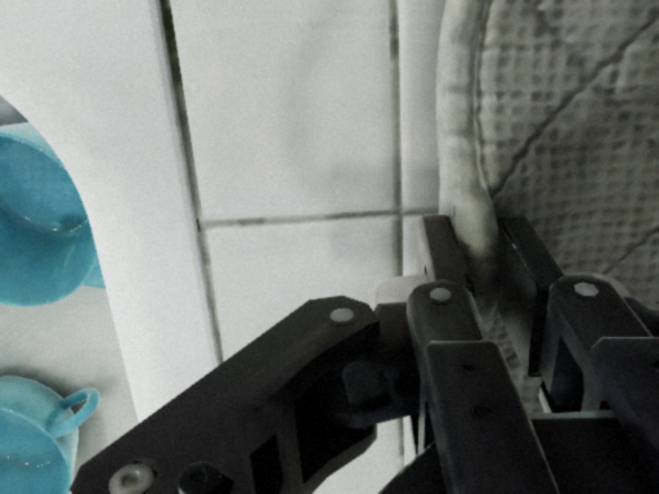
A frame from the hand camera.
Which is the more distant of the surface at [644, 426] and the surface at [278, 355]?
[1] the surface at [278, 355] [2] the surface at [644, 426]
[1]

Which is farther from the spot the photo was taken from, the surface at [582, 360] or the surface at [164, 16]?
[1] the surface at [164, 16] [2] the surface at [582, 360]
[1]

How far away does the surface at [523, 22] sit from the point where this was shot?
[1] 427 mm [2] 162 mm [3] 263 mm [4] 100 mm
[2]

